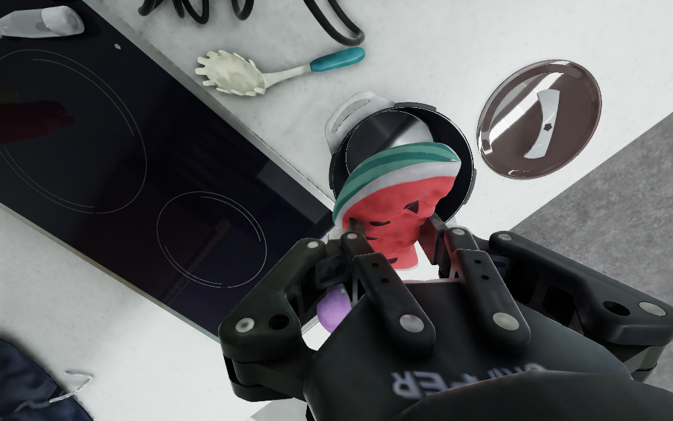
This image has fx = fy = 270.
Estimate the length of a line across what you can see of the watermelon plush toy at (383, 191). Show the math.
Physical size ≈ 5.2 cm
Edge pixels: (349, 176), (432, 213)
Apparent size = √((432 - 349)² + (213 - 176)²) = 91 px
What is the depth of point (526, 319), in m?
0.082
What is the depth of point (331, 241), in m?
0.134
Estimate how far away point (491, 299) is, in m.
0.081
